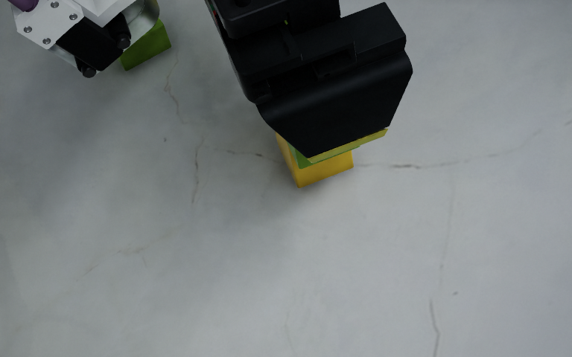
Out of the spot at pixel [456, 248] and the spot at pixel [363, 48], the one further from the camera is the spot at pixel [456, 248].
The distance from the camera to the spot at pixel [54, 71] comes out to 0.534 metres.
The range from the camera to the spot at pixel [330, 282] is 0.428 metres.
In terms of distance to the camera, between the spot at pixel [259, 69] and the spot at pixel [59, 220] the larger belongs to the spot at pixel [59, 220].
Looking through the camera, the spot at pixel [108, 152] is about 0.493 metres away.
